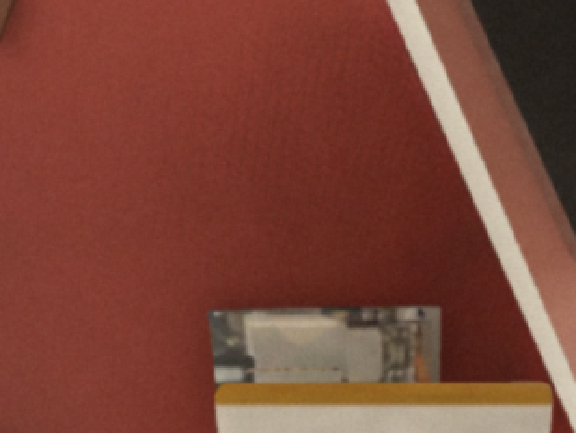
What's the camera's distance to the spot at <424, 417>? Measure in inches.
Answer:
~4.8 inches.
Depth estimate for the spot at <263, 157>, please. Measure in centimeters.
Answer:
~15.2 centimeters.
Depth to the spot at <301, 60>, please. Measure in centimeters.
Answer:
~14.4 centimeters.
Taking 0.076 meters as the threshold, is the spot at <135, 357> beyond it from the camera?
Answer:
Yes.
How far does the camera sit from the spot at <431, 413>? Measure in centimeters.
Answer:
~12.2 centimeters.
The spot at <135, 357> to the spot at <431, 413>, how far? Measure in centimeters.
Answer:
~7.9 centimeters.
